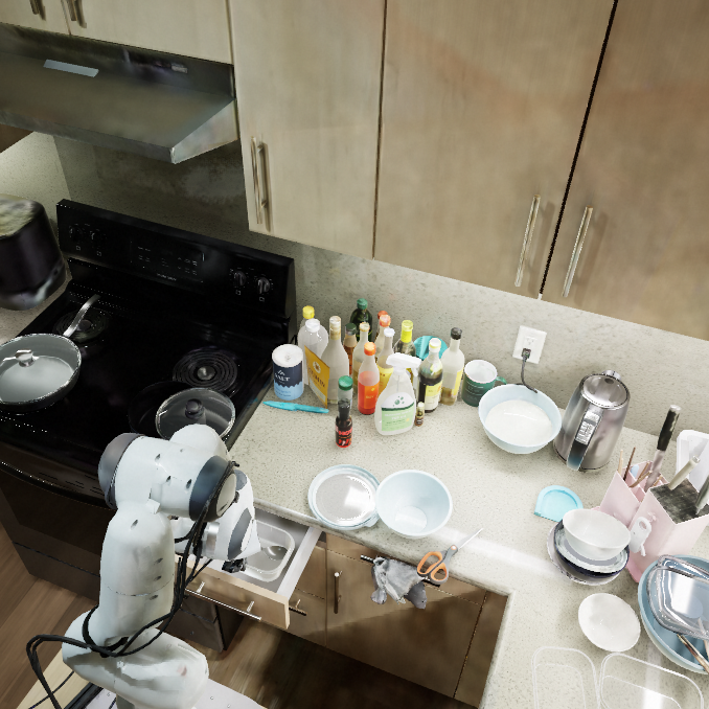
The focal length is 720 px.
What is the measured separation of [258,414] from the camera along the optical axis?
2.011 metres

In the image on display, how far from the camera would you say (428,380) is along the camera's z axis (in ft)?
6.331

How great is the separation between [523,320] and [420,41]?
34.75 inches

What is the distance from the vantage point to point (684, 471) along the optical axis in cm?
152.8

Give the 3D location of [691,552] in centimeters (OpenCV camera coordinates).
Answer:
(81.4, 47.8, 173.5)

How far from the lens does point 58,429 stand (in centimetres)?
189.2

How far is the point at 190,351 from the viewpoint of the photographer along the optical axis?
2.106m

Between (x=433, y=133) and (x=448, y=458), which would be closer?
(x=433, y=133)

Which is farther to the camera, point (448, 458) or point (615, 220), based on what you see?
point (448, 458)

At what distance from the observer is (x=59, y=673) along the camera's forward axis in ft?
5.052

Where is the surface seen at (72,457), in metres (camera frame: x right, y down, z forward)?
(-0.713, 0.260, 1.822)

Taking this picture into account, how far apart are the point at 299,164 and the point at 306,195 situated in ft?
0.231

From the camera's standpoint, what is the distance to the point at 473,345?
2023 mm

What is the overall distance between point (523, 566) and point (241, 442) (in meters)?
0.788

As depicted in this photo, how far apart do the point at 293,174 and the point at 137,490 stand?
0.737 m

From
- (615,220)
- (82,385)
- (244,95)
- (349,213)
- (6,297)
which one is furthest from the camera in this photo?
(6,297)

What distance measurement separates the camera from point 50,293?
2.326m
